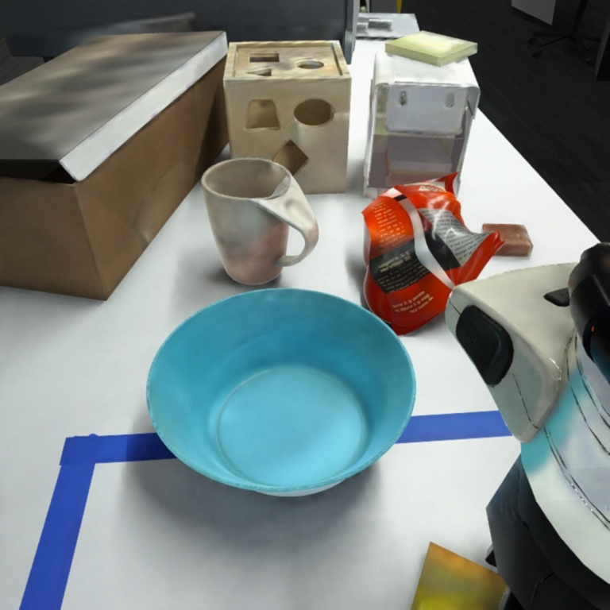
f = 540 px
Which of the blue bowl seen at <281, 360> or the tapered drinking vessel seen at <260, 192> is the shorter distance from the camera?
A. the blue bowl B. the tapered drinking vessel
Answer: A. the blue bowl
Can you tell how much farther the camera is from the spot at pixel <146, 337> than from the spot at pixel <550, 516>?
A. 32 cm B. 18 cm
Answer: A. 32 cm
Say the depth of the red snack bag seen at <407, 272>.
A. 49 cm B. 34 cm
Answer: A. 49 cm
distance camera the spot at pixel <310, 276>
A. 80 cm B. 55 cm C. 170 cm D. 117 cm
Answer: B. 55 cm
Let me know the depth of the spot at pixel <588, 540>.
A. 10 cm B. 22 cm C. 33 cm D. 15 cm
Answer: D. 15 cm
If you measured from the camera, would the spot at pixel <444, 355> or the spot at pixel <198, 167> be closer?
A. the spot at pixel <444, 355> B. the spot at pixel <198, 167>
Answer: A. the spot at pixel <444, 355>
